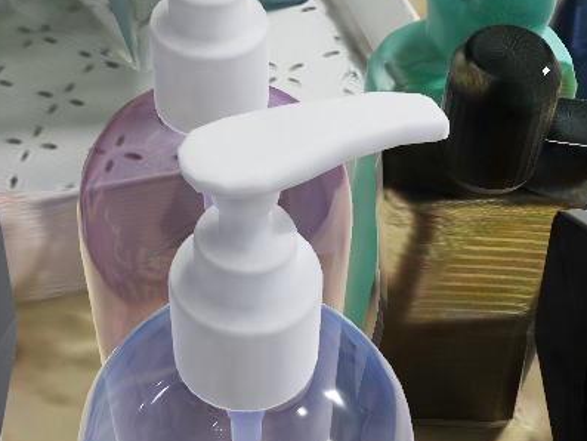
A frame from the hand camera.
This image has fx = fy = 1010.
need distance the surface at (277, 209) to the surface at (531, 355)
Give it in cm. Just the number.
18.2

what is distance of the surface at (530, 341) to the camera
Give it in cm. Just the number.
31.9

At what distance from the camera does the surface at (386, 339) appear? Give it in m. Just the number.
0.321

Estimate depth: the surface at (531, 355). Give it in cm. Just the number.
32.6

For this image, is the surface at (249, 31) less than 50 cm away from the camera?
Yes

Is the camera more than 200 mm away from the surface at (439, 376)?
Yes

